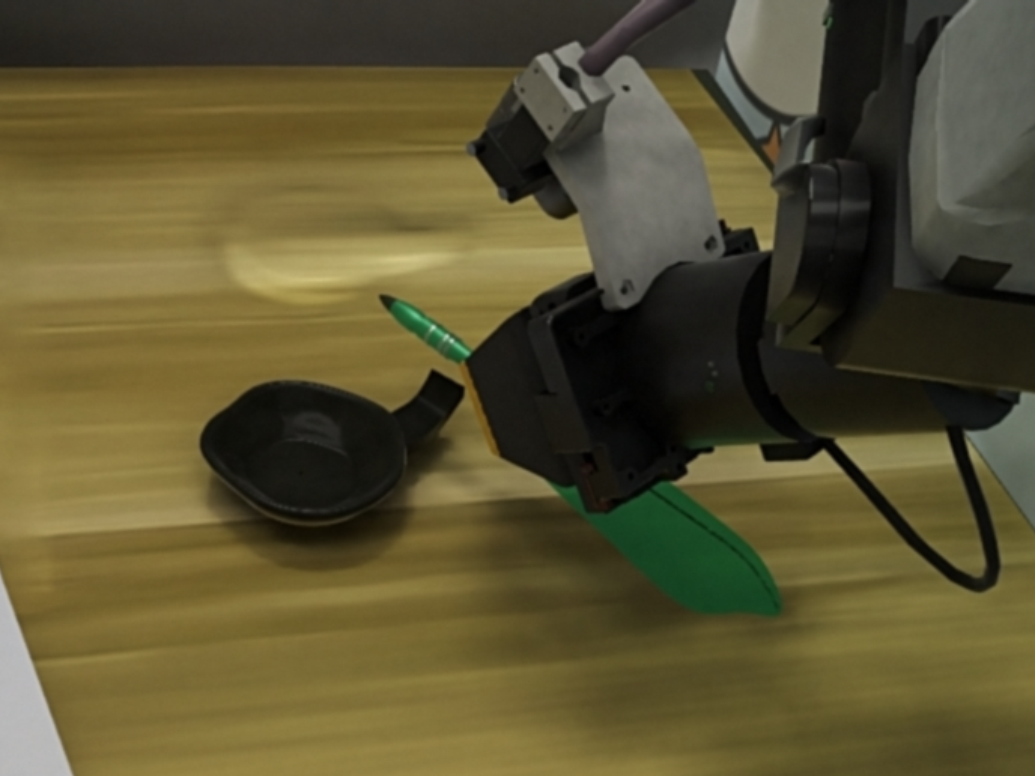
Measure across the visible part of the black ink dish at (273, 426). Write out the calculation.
True span ≈ 8.4 cm
Edge pixels: (204, 460), (428, 443)
Apparent span = √((428 − 204)² + (460 − 443)²) = 225 px
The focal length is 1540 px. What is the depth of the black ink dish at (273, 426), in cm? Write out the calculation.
Depth = focal length × true span ÷ apparent span = 1540 × 8.4 ÷ 225 = 57.5 cm
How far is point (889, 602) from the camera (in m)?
0.557
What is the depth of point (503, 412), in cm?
51.0
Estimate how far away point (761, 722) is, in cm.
50.4
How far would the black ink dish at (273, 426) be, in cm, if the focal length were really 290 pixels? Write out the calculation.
Depth = focal length × true span ÷ apparent span = 290 × 8.4 ÷ 225 = 10.8 cm
